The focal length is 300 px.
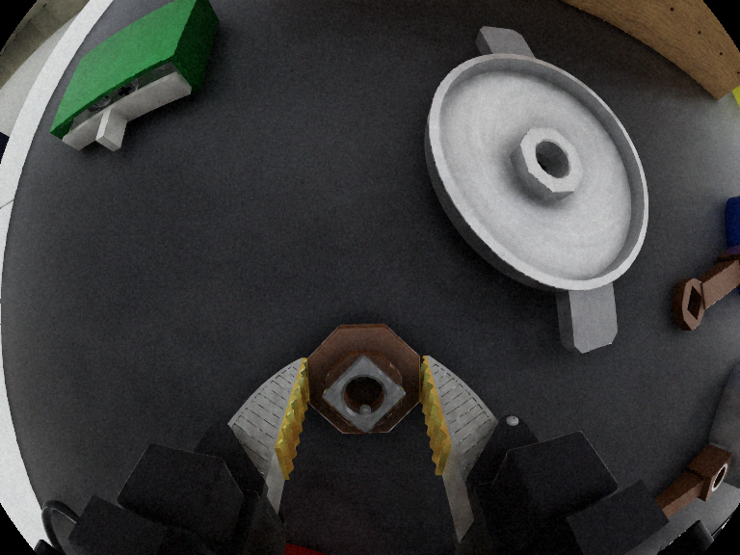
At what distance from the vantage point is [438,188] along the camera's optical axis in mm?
105

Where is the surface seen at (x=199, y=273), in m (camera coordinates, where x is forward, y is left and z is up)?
(0.127, 0.081, 0.002)

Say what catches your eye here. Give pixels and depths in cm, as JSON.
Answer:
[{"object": "lid", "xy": [585, 186], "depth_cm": 11.4}, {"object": "handle", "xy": [703, 298], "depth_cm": 10.6}, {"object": "knob", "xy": [374, 397], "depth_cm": 9.2}]

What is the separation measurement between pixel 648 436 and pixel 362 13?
0.33m

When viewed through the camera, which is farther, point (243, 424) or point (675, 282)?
point (675, 282)

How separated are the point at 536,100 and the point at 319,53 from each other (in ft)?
0.40

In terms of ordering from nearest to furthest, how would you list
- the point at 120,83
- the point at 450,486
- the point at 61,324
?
the point at 450,486 < the point at 120,83 < the point at 61,324

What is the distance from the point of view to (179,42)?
10.5cm

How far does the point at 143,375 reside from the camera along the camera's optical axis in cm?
12.3

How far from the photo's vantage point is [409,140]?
0.432ft

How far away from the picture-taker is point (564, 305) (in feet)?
0.33

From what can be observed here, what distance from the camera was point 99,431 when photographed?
119 mm

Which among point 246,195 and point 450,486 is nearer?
point 450,486

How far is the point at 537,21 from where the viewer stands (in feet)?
0.47

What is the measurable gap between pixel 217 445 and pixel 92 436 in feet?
0.57

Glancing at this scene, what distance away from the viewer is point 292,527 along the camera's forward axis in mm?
113

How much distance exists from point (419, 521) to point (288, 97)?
9.04 inches

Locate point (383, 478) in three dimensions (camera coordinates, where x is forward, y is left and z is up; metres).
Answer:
(0.116, -0.006, -0.093)
